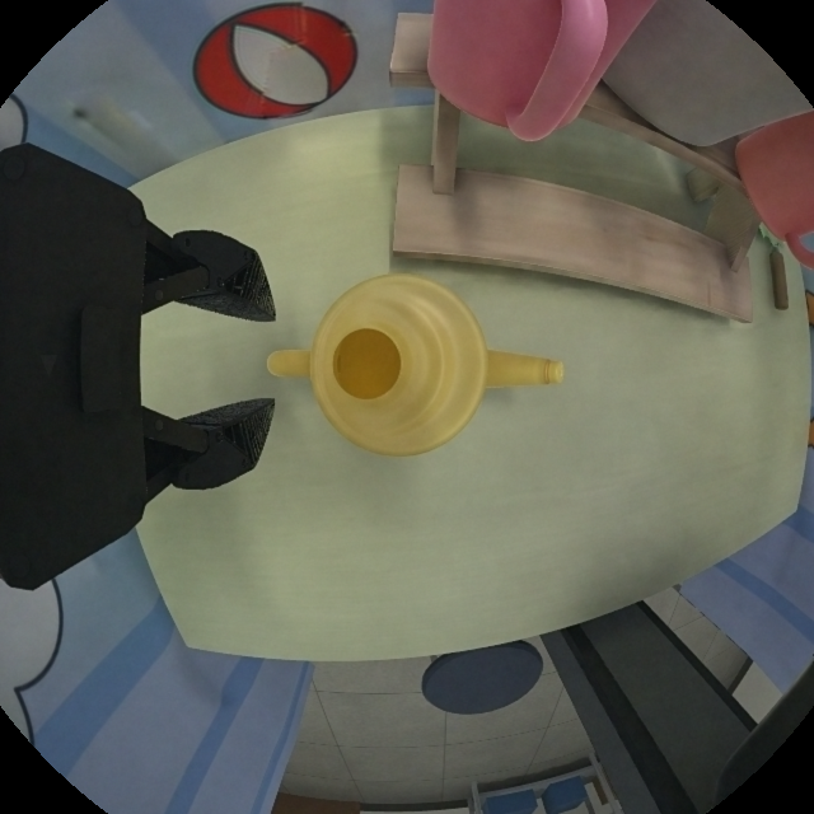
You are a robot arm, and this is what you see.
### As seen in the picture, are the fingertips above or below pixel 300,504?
Above.

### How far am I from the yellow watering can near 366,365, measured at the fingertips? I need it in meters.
0.110

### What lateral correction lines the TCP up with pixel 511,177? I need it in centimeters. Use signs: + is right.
16.1

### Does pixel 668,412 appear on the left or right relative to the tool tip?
right

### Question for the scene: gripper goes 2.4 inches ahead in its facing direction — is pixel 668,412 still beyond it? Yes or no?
Yes.

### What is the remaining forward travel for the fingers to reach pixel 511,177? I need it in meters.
0.070

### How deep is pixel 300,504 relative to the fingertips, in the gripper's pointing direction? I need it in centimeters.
10.0

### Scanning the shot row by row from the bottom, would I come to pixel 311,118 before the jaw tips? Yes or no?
No.

